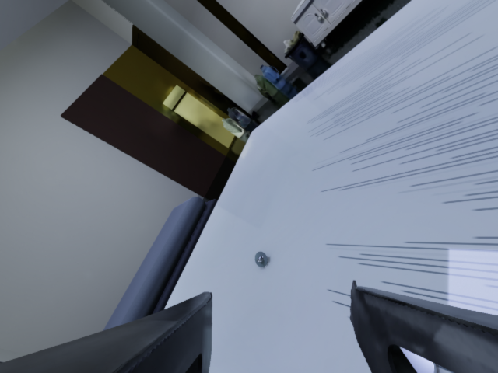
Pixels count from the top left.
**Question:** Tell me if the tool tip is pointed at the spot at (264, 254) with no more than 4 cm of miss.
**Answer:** no

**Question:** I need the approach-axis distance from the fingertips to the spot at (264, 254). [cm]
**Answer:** 25.5 cm

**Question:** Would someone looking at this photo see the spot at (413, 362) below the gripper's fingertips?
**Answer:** yes

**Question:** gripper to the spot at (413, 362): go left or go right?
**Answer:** right

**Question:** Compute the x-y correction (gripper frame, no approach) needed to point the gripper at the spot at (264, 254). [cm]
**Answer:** 1.3 cm right, then 7.8 cm down

